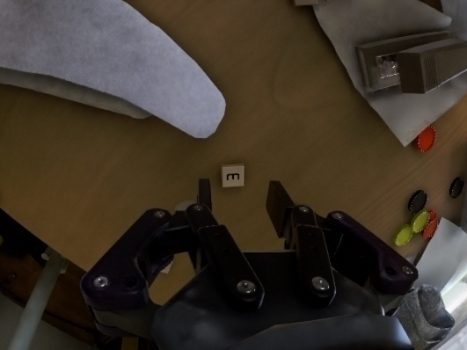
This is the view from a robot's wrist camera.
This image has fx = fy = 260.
How much do I need to move up or down, in my own frame, to center the gripper on the yellow disc located at column 406, row 234?
1: down by 9.2 centimetres
2: up by 9.2 centimetres
Answer: 1
For the gripper to line up with the spot at column 295, row 5, what vertical move in the end effector's frame is needed?
1: down by 13.7 centimetres
2: up by 13.7 centimetres
Answer: 2
Need to align with the spot at column 440, row 129: what's my horizontal and vertical correction?
1: right by 25.0 centimetres / up by 5.1 centimetres
2: left by 25.0 centimetres / up by 5.1 centimetres
3: left by 25.0 centimetres / down by 5.1 centimetres
4: right by 25.0 centimetres / down by 5.1 centimetres
Answer: 1
What's the approach distance from the fingertips to the spot at column 440, row 129?
1: 6.1 centimetres
2: 2.9 centimetres
Answer: 1
Distance, please: fingertips to the spot at column 256, row 168.
1: 3.6 centimetres
2: 2.1 centimetres
3: 6.0 centimetres
4: 1.3 centimetres
Answer: 3
Estimate how far the yellow disc located at column 406, row 234 sits to the left or right of the gripper tips.
1: right by 24.6 centimetres
2: left by 24.6 centimetres
Answer: 1
How far does the TCP still need to travel forward to reach the level of the yellow disc located at column 406, row 234?
1: 8.2 centimetres
2: 4.2 centimetres
3: 3.0 centimetres
4: 5.9 centimetres
Answer: 4
How far is it, along the gripper's heading, from the fingertips to the spot at column 295, row 5?
1: 10.3 centimetres
2: 2.6 centimetres
3: 20.6 centimetres
4: 5.1 centimetres
Answer: 4
